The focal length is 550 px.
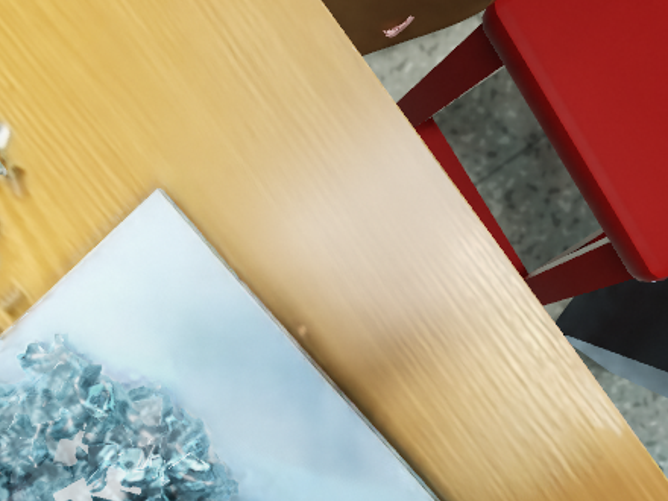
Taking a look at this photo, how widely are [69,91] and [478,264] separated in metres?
0.163

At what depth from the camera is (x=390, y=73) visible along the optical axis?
94.0cm

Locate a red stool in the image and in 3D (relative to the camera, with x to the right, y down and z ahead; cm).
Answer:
[650, 52], at (26.8, -16.1, 47.4)

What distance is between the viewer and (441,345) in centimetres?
20.6

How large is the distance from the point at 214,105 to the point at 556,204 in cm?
82.2

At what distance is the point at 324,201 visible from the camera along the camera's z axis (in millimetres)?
209

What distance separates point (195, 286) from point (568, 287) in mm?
543

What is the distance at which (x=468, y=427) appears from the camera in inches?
8.04

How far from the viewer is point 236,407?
20.1 centimetres

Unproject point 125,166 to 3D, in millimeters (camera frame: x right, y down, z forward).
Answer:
(-76, -29, 214)

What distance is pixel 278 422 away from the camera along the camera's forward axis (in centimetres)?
20.0

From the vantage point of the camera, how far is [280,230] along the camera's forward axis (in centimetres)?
21.0

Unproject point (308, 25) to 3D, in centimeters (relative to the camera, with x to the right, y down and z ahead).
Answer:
(-0.8, -7.8, 21.1)

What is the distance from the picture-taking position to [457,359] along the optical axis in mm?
205

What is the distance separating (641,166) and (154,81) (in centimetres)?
41.9
